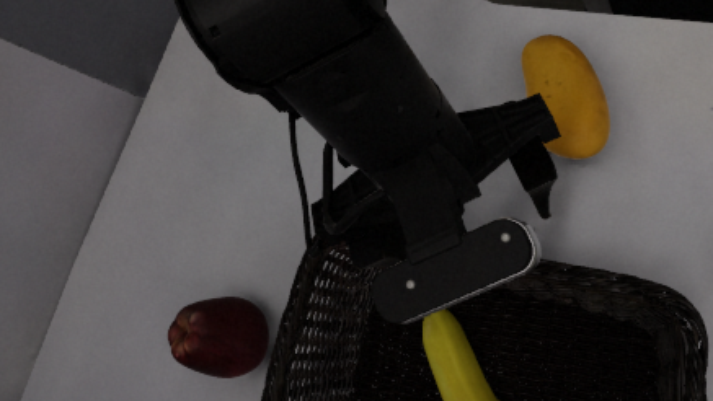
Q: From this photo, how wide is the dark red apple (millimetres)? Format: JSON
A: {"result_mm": 86}
